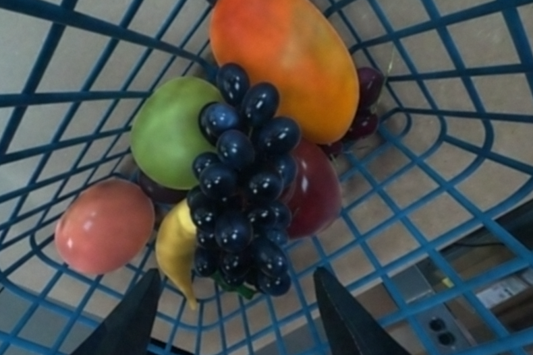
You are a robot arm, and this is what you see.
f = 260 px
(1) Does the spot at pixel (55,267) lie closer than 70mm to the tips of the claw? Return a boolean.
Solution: False
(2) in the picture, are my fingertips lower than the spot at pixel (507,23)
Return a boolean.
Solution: True.
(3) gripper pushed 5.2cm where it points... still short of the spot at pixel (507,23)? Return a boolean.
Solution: False
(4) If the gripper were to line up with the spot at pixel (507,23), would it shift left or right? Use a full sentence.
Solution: For alignment with the spot at pixel (507,23), the direction of travel is right.
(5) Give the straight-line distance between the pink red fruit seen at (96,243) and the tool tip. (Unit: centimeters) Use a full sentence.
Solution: The gap from the gripper tips to the pink red fruit seen at (96,243) is around 10.4cm.
